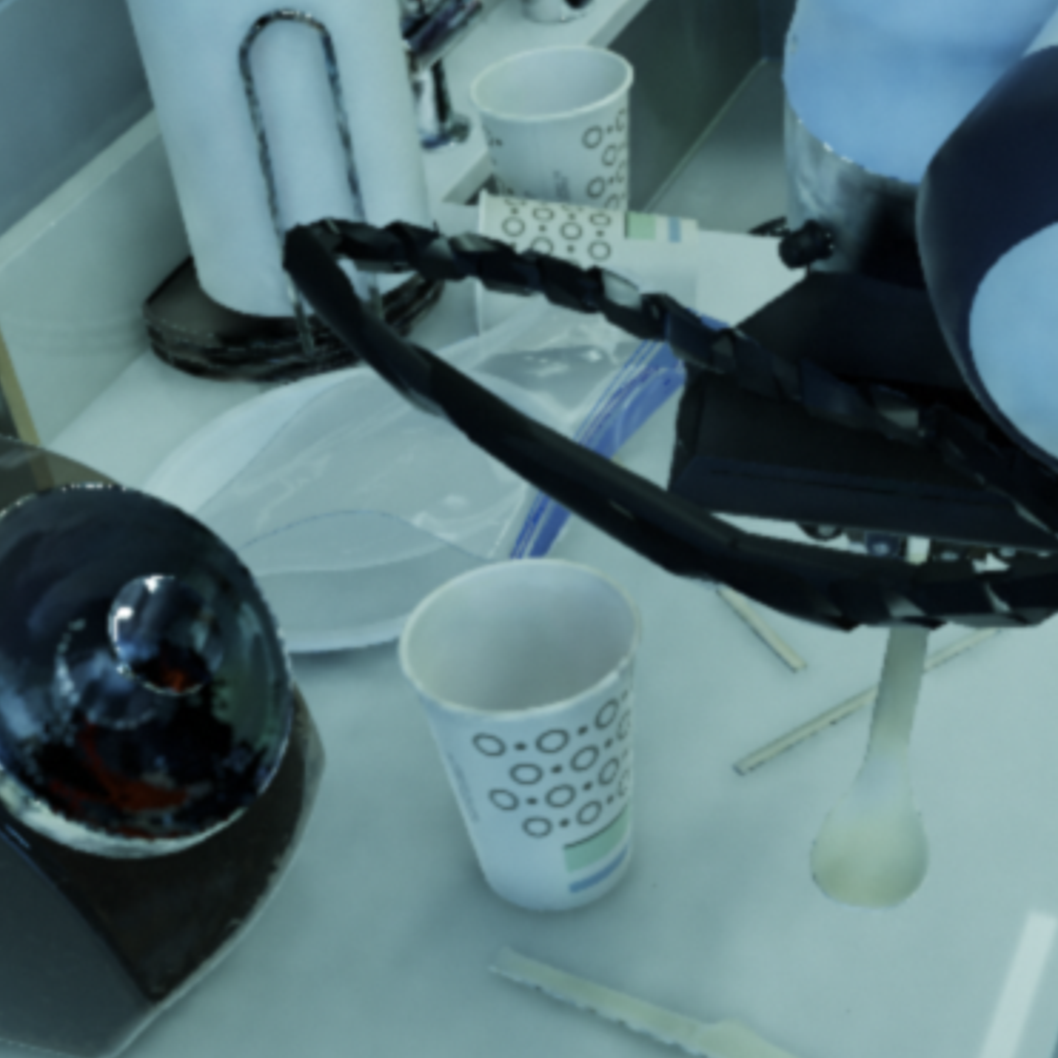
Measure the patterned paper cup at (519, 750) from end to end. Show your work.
Real size ≈ 13.4 cm
Endpoints: (519, 558), (519, 906)
Size in the image = 906 - 558 = 348 px
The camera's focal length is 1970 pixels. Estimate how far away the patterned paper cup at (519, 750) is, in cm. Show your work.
Distance = focal length × real size / size in the image = 1970 × 13.4 / 348 = 75.9 cm
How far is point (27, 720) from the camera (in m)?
0.630
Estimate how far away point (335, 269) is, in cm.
44.5
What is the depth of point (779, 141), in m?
1.588
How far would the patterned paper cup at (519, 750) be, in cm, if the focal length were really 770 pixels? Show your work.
Distance = focal length × real size / size in the image = 770 × 13.4 / 348 = 29.6 cm
